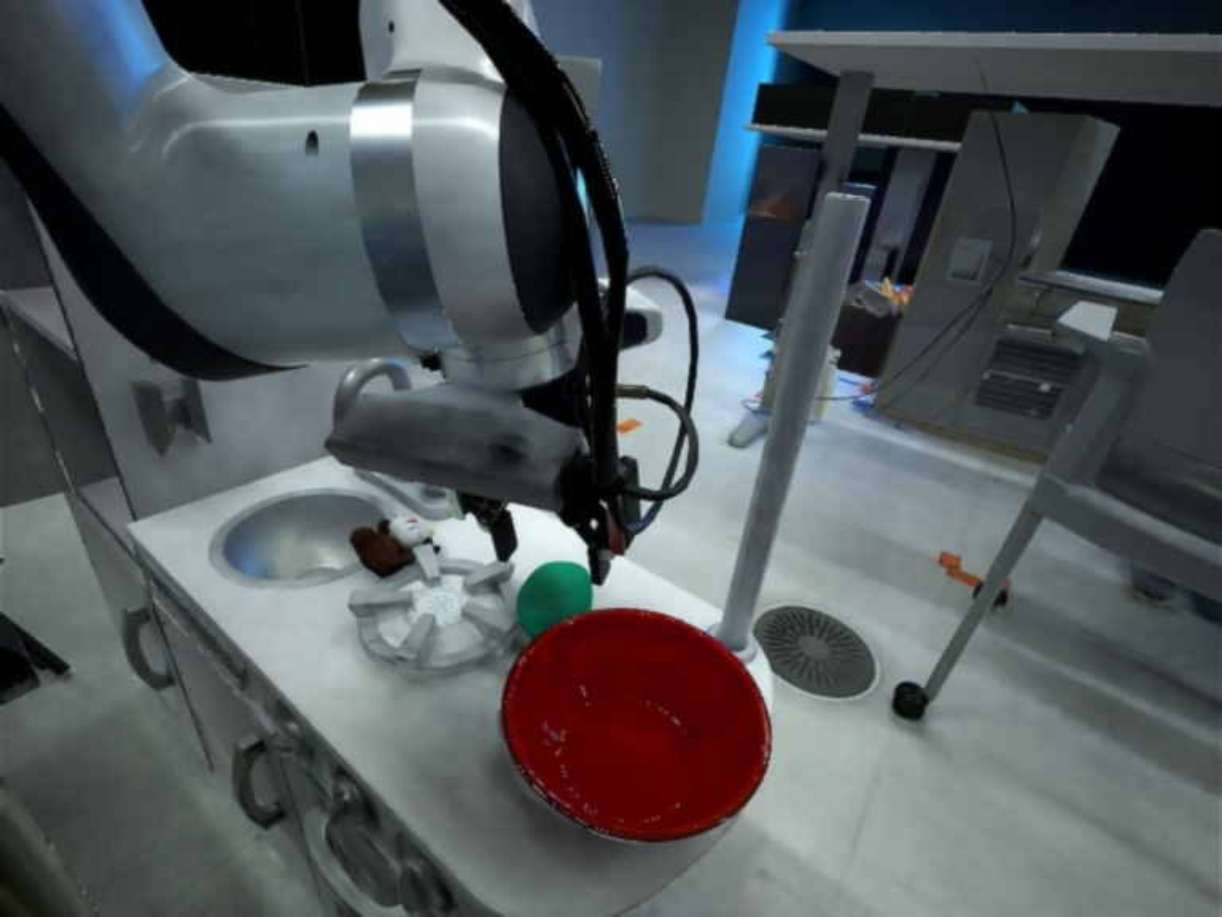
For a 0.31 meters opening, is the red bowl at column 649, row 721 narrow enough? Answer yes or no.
Yes.
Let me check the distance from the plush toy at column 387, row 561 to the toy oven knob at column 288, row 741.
Roughly 0.149 meters.
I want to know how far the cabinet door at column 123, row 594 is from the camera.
Roughly 0.709 meters.
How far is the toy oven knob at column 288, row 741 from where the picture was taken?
Roughly 0.442 meters.
